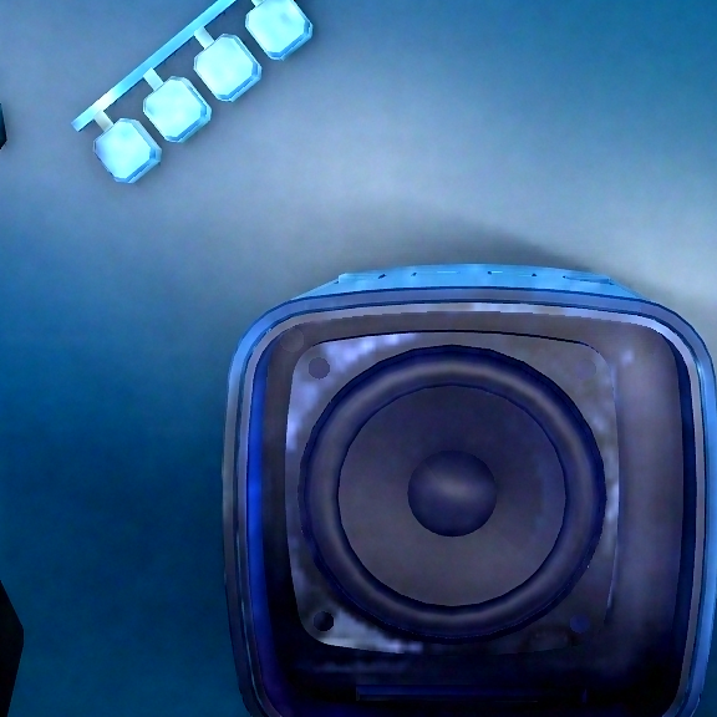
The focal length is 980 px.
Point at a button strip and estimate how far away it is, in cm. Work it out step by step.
Location: (128, 153)
Opposite edges: (149, 58), (204, 124)
Apparent size = √((204 − 149)² + (124 − 58)²) = 86 px
Actual size ≈ 1.7 cm
Distance from the camera = focal length × actual size / apparent size = 980 × 1.7 / 86 = 19.4 cm
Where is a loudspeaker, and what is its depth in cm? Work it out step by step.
Location: (387, 533)
Opposite edges: (285, 492), (618, 492)
Apparent size = 618 − 285 = 333 px
Actual size ≈ 5.2 cm
Distance from the camera = focal length × actual size / apparent size = 980 × 5.2 / 333 = 15.3 cm
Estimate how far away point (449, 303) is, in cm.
14.1
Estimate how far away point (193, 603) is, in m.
0.215
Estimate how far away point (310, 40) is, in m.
0.197
